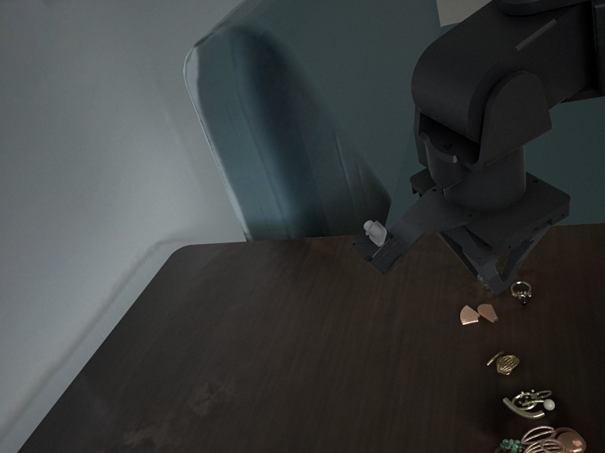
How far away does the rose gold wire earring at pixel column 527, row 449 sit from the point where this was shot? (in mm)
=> Close to 376 mm.
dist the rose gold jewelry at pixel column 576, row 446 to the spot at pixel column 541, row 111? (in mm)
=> roughly 222 mm
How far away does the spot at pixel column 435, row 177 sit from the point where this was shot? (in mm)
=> The spot at pixel column 435, row 177 sits about 378 mm away.
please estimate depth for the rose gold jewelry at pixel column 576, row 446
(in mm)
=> 361 mm from the camera.
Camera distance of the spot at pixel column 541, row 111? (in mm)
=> Approximately 328 mm.
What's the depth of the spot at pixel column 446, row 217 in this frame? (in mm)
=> Looks like 378 mm.
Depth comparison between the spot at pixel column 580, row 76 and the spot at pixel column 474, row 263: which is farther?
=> The spot at pixel column 474, row 263 is the more distant one.
